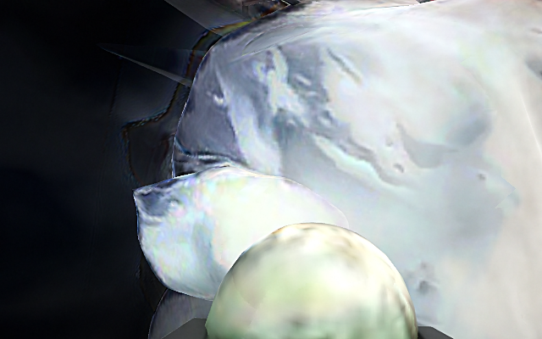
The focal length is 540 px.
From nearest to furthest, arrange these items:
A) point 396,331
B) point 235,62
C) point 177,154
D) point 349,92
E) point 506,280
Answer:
point 396,331, point 506,280, point 349,92, point 235,62, point 177,154

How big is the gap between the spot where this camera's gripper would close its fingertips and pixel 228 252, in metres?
0.092

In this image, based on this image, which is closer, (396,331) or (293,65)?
(396,331)

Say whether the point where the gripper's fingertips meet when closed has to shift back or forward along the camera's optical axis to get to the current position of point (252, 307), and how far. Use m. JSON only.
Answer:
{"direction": "back", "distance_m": 0.017}

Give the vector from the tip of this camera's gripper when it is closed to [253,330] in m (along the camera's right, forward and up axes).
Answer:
(-0.009, -0.018, 0.009)

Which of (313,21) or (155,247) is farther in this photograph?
(313,21)

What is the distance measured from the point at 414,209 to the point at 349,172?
26mm

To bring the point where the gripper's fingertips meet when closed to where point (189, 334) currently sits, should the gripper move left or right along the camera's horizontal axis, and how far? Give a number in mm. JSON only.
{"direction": "left", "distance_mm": 20}

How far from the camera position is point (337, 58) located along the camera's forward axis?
0.197 metres

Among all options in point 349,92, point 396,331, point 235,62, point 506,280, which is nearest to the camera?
point 396,331

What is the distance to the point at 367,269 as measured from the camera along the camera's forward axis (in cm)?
9.2

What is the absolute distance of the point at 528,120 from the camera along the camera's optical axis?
0.625ft

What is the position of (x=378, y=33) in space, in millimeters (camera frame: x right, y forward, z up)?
(40, 202, 51)

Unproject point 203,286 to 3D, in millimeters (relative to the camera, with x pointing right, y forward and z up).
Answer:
(-25, 201, -44)

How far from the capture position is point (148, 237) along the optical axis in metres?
0.210

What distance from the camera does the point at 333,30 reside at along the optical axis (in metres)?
0.207

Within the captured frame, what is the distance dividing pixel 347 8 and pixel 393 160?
0.263ft

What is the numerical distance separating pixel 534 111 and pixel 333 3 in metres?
0.096

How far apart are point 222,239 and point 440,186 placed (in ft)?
0.259

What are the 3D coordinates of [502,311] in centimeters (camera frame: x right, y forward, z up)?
(7.2, 16.8, -4.4)

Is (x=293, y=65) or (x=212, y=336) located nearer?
(x=212, y=336)

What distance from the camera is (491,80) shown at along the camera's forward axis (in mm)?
189

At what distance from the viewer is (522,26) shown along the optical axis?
202mm

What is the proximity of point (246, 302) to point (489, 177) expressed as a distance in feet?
0.401

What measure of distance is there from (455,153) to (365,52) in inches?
1.93

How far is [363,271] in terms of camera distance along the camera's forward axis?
92 mm

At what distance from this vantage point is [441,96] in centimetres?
18.7
